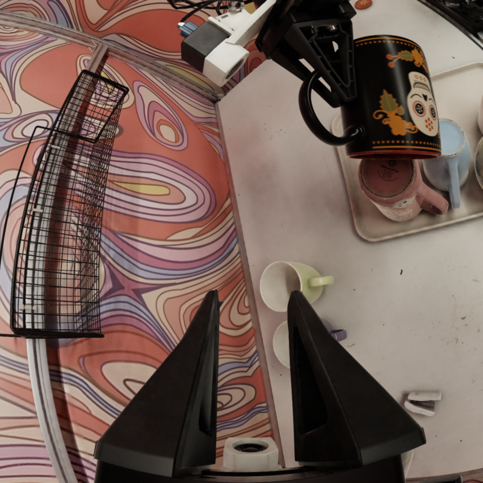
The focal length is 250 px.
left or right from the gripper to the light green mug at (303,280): Right
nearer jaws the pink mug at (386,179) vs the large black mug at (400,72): The large black mug
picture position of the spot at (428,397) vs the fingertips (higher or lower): Lower
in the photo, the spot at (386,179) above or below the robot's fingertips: Above
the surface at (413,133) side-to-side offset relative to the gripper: Right 0.13 m
